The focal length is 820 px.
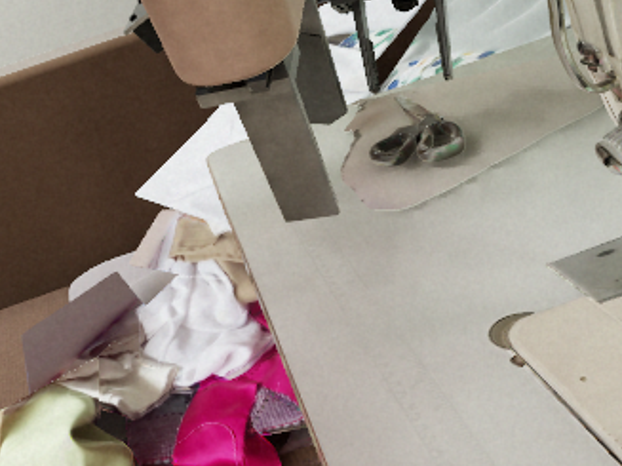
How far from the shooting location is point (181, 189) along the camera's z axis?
4.192 feet

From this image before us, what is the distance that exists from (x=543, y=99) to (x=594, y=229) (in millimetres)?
263

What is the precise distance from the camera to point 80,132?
1632 mm

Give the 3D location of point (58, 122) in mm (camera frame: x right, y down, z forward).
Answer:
(-517, -226, 1614)

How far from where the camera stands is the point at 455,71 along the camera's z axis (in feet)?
3.09

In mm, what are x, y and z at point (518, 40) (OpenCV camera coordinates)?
(299, -283, 1209)

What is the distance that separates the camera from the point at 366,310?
52.2cm

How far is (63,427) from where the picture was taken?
3.226 ft

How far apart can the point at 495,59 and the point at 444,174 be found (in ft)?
1.04

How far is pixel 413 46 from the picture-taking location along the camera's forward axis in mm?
1422

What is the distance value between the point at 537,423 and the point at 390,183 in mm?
324

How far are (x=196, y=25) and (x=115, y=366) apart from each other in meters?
0.95

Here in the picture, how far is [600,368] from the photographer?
1.368ft

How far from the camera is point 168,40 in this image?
0.916ft
